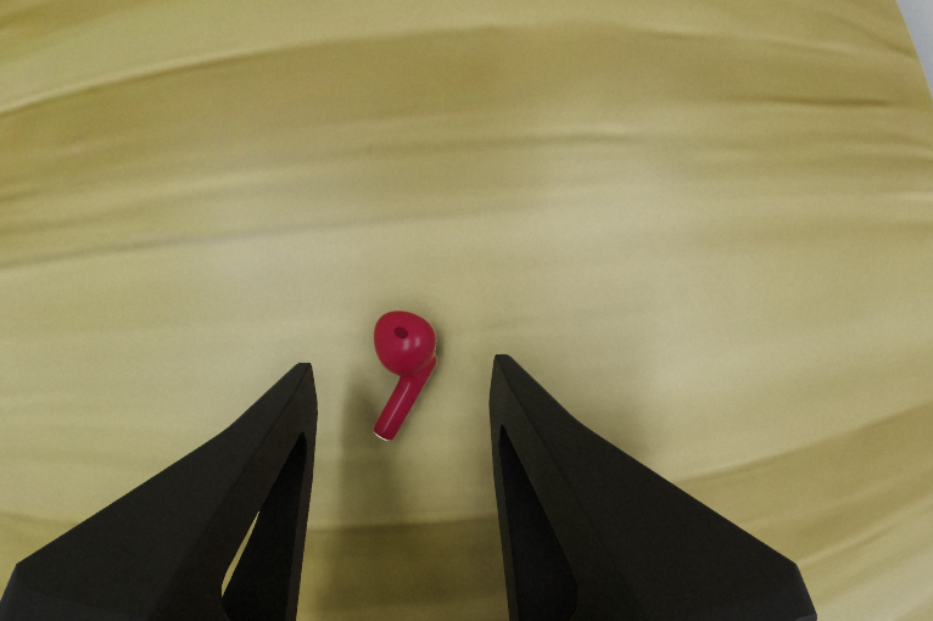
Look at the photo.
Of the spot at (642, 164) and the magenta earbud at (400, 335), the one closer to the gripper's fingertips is the magenta earbud at (400, 335).
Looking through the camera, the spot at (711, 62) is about 15.5cm away.
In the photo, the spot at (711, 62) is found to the right of the gripper.
